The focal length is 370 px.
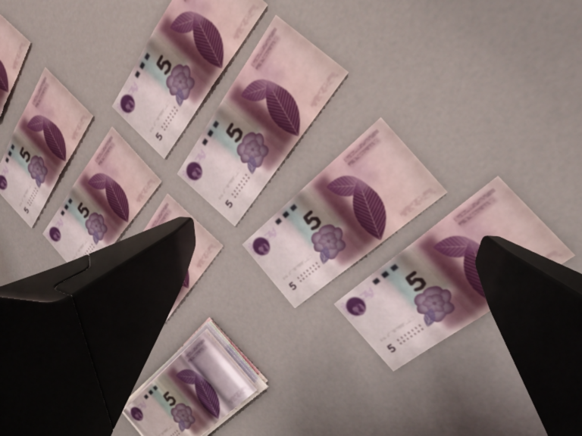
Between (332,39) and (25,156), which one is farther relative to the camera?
(25,156)

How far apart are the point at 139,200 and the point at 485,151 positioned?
258 mm

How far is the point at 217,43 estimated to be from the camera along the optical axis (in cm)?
25.9

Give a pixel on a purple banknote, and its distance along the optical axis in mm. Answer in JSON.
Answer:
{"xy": [397, 306], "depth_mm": 252}

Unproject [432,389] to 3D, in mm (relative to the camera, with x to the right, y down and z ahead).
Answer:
(99, 120, 256)

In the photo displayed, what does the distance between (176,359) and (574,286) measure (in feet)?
0.996

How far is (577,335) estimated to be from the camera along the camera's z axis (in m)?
0.073

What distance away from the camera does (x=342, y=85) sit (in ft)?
0.784

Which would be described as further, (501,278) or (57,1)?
(57,1)

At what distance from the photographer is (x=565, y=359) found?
76 mm

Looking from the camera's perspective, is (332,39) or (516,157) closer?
(516,157)

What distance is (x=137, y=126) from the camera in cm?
29.3

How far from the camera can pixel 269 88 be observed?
0.829 feet

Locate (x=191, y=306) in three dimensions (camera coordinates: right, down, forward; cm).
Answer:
(-8.4, 7.5, 31.0)

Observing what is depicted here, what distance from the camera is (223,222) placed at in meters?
0.286

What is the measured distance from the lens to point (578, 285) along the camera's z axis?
3.01 inches

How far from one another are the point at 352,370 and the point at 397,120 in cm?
18.1

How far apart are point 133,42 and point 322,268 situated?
0.737ft
